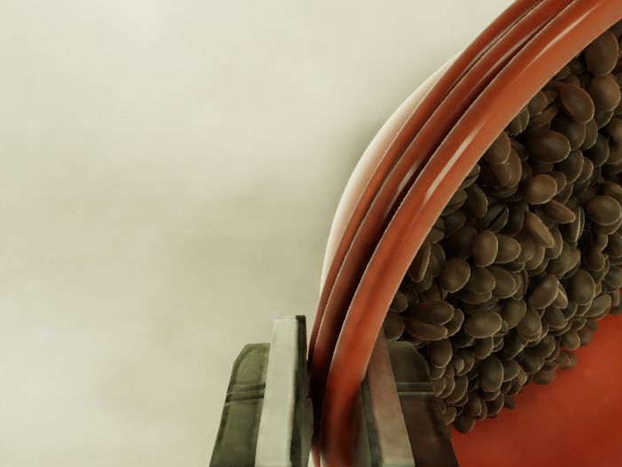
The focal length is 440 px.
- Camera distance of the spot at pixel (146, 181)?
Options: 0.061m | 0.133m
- 0.133m
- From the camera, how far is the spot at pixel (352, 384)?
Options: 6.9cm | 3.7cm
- 6.9cm
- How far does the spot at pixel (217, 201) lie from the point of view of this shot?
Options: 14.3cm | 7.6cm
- 14.3cm
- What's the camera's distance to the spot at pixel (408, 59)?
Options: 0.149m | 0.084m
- 0.149m
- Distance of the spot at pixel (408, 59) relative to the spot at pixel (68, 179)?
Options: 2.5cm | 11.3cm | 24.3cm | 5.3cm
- 11.3cm
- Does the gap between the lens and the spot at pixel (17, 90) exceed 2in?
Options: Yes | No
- Yes
